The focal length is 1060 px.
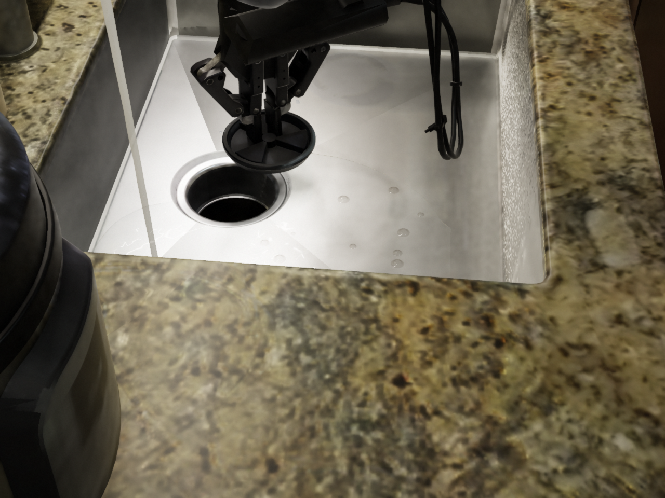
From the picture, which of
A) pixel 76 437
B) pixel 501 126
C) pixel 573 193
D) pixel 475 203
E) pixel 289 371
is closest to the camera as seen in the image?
pixel 76 437

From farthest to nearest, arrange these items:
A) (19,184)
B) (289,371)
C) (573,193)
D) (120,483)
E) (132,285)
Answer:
1. (573,193)
2. (132,285)
3. (289,371)
4. (120,483)
5. (19,184)

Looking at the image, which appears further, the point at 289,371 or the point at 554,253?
the point at 554,253

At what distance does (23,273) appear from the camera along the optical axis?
17.89 inches

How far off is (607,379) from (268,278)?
237 mm

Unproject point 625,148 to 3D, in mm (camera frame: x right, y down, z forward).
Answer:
(233, -80, 846)

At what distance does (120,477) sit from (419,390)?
0.622 ft

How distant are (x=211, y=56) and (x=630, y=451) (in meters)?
0.741

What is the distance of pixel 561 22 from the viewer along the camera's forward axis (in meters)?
0.983

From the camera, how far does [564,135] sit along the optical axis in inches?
33.77

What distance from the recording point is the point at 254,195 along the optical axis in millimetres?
1109

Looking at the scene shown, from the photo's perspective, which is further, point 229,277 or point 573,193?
point 573,193

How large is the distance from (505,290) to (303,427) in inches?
7.10

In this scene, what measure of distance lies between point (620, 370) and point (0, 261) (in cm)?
41.0

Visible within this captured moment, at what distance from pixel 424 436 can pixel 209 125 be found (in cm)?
56.9

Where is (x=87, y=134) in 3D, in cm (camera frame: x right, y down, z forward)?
(-21.7, -10.2, 93.7)

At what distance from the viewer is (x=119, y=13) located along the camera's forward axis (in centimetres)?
101.0

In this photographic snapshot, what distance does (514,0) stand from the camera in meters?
1.122

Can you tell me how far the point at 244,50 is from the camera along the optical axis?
0.838 m

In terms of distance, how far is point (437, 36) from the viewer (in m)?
0.823

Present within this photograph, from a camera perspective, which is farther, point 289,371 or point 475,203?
point 475,203

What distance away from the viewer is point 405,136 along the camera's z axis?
110.7 cm

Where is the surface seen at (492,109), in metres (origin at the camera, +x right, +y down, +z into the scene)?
(0.172, -0.150, 1.139)
